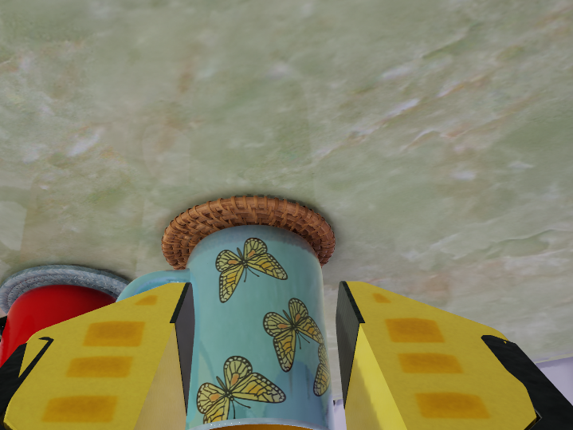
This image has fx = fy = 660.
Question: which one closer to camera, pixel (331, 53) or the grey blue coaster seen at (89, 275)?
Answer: Pixel (331, 53)

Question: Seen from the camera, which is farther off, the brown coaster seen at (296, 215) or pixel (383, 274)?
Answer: Pixel (383, 274)

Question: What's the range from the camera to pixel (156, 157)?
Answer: 342 millimeters

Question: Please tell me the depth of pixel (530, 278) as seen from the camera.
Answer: 474 millimeters

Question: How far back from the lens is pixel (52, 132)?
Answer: 321 millimeters

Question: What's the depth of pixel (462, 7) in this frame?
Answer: 272 millimeters

